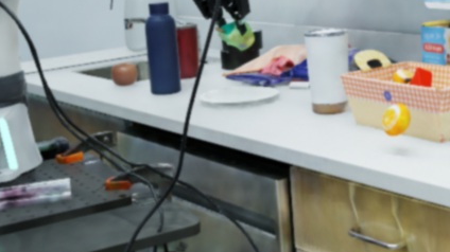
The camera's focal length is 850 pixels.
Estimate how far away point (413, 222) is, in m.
1.283
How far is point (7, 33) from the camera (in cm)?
120.4
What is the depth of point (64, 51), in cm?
339.5
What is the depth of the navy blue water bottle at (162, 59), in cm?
199.1
